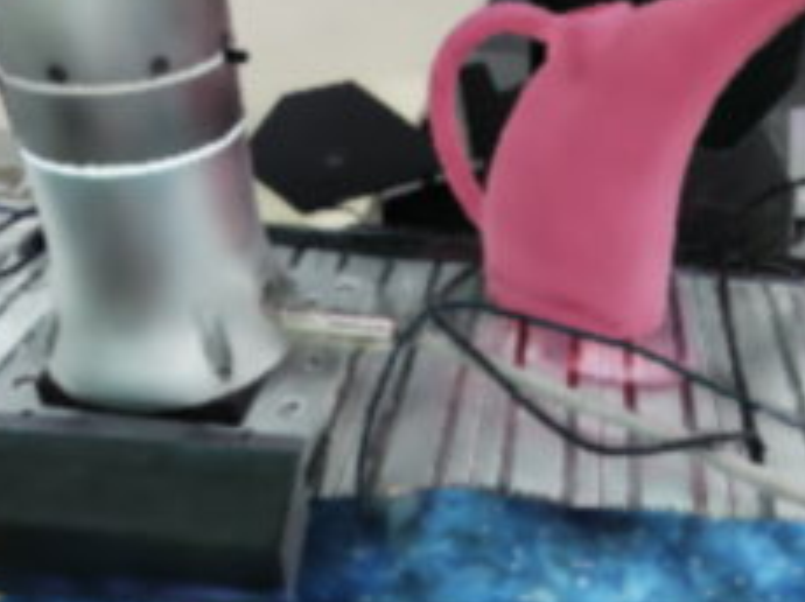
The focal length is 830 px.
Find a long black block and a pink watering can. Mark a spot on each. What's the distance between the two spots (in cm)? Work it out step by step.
Long black block: at (110, 540), depth: about 40.7 cm
Pink watering can: at (607, 274), depth: about 59.8 cm
Difference in the image plane: about 29.2 cm
Depth difference = 59.8 - 40.7 = 19.1 cm
Total distance = sqrt(difference in the image plane^2 + depth difference^2) = sqrt(29.2^2 + 19.1^2) = 34.9 cm
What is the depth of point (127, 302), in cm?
48.0
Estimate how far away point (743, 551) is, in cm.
47.6
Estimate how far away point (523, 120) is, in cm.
57.7
